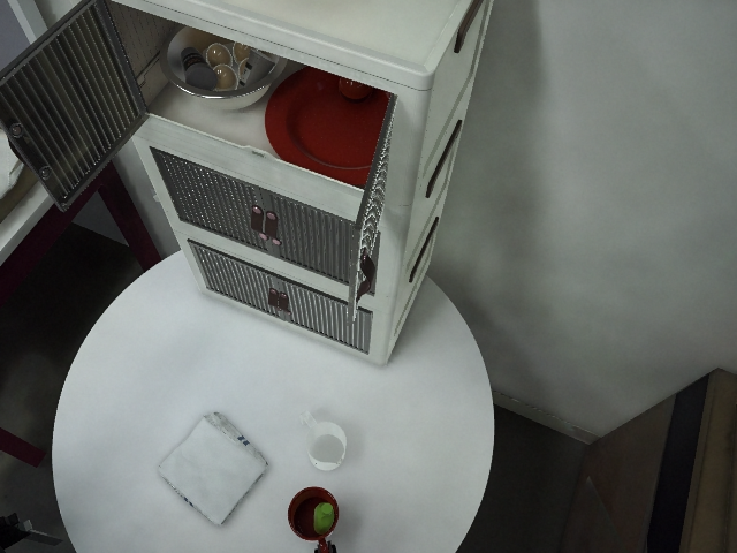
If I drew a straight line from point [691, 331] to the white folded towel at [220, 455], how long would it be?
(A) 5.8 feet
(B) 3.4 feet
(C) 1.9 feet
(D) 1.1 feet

(B)

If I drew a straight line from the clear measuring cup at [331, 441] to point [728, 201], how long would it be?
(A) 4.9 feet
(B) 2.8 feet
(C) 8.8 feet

(B)

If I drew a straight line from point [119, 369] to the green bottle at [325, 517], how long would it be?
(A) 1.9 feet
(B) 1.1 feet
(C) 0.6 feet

(A)

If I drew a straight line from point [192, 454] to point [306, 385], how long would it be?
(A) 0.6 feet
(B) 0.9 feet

(B)

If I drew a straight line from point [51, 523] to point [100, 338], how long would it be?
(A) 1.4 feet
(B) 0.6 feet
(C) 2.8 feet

(C)

